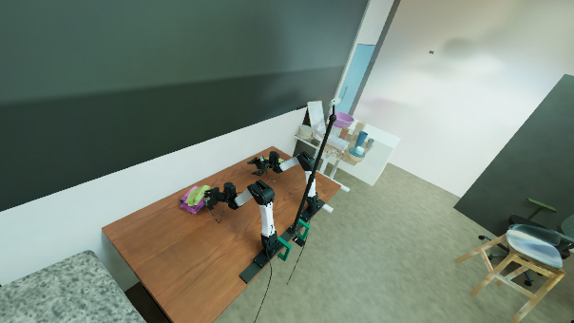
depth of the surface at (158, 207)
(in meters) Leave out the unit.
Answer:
1.50
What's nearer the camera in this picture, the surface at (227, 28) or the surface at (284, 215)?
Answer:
surface at (227, 28)
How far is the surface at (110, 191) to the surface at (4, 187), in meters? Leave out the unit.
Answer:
0.41
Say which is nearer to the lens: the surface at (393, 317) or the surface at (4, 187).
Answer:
surface at (4, 187)
